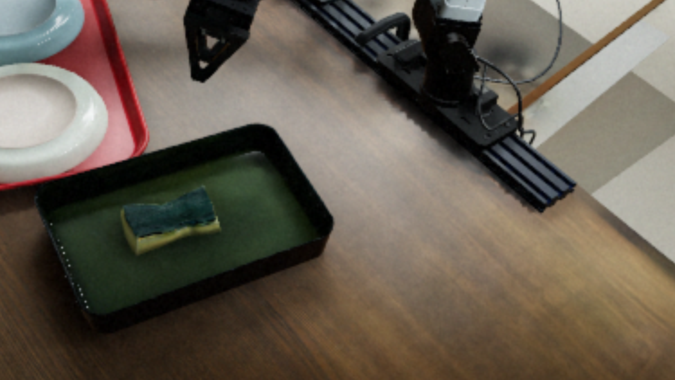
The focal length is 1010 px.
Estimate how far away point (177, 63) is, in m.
1.27
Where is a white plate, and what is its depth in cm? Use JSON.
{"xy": [9, 137], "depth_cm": 110.7}
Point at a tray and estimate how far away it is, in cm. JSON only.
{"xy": [242, 197], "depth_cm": 111.7}
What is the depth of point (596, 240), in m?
1.17
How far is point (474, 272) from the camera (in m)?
1.11
